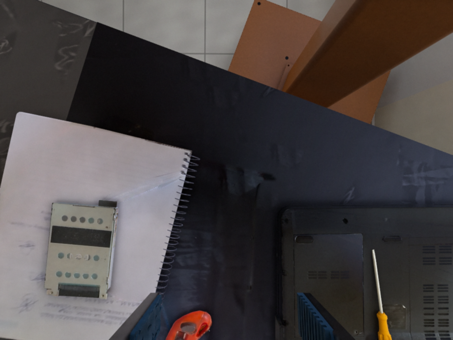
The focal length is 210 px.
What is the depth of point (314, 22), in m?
0.774
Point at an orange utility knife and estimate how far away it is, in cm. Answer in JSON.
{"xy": [201, 319], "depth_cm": 28.4}
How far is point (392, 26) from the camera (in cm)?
30.7
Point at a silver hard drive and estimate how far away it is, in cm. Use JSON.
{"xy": [80, 256], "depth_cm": 25.7}
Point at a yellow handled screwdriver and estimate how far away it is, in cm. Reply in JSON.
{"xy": [383, 333], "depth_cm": 25.0}
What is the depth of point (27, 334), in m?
0.266
